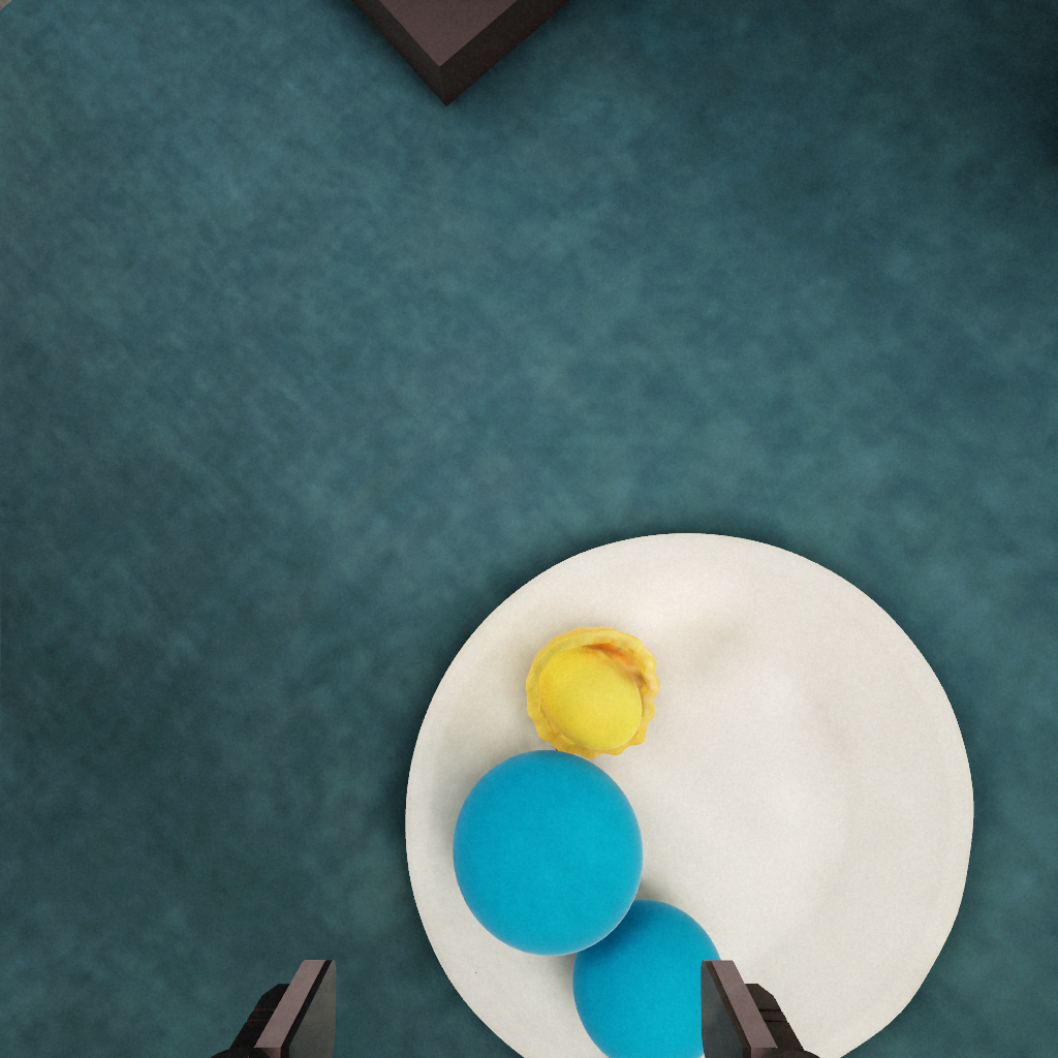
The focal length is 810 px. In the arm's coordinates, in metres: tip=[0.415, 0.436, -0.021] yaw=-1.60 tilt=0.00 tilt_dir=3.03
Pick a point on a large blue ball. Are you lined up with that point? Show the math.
Large blue ball: pixel (551, 826)
Where the gripper would land: (520, 912)
Offset right in the image ≈ 0.008 m
Offset up in the image ≈ 0.025 m
Image right, in the arm's axes = (cos(yaw), sin(yaw)) = (cos(-1.60), sin(-1.60)) = (-0.029, -1.000)
Image up, in the arm's axes = (-sin(yaw), cos(yaw)) = (1.000, -0.029)
Move = offset right · image right + offset up · image up = 0.008 · (-0.029, -1.000) + 0.025 · (1.000, -0.029) = (0.025, -0.009) m
Target = tip + move = (0.415, 0.436) + (0.025, -0.009) = (0.440, 0.427) m
Length of the move = √(0.025² + (-0.009)²) = 0.027 m
Lined up (within 0.02 m)? 0.027 ≥ 0.02, so no
